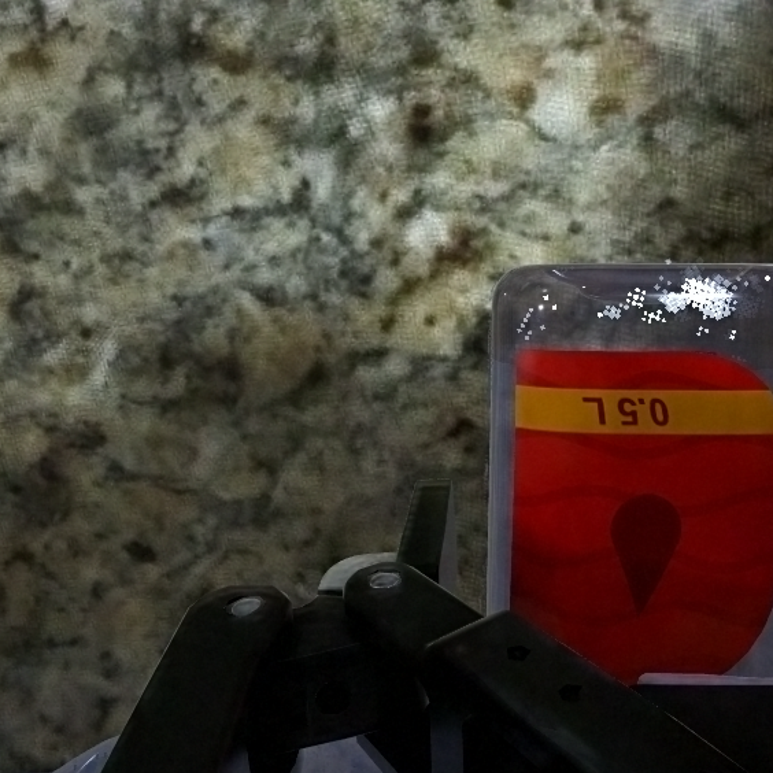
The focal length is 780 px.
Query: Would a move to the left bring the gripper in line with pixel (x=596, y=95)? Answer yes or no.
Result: yes
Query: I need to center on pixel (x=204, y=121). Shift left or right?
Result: left
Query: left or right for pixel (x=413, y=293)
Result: left
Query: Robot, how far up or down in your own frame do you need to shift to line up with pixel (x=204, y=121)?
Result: 0.079 m up
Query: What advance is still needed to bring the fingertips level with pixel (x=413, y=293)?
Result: around 0.039 m
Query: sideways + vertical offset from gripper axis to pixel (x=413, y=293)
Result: 0.056 m left, 0.038 m up
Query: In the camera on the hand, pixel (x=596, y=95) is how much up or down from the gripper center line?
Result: 0.085 m up
